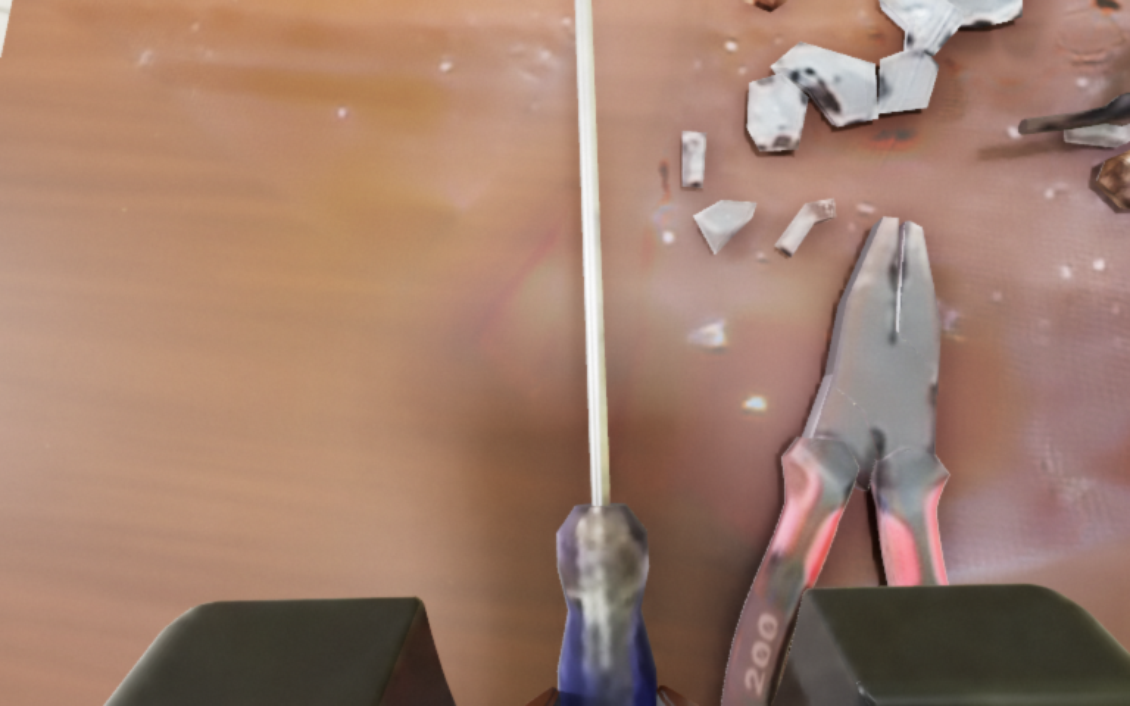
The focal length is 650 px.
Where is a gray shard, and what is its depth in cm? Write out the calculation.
Location: (720, 230)
Endpoints: (704, 235), (756, 206)
Size in pixels = sqrt((756 - 704)**2 + (235 - 206)**2) = 60 px
Physical size ~ 1.9 cm
Distance = focal length * physical size / size in pixels = 650 * 1.9 / 60 = 20.6 cm
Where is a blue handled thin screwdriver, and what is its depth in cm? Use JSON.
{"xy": [601, 556], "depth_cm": 13.9}
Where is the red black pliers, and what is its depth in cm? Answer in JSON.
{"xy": [874, 415], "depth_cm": 18.9}
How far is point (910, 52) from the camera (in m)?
0.210
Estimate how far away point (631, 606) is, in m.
0.141
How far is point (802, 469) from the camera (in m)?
0.186
